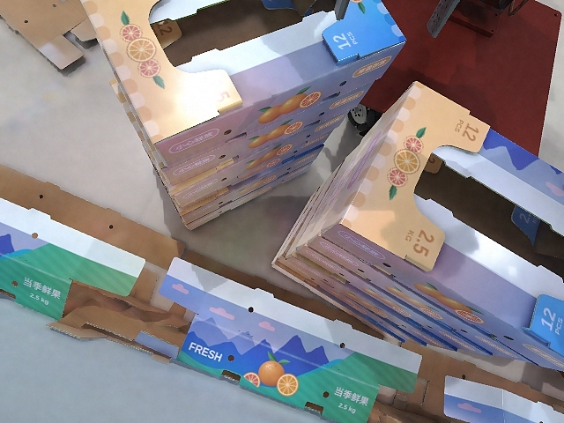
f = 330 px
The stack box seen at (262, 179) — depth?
I'd say 33 inches.
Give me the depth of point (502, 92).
It's roughly 35 inches from the lens.
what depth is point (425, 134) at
Its depth is about 18 inches.
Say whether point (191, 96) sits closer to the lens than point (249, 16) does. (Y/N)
Y
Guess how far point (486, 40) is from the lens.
Roughly 36 inches from the viewpoint.
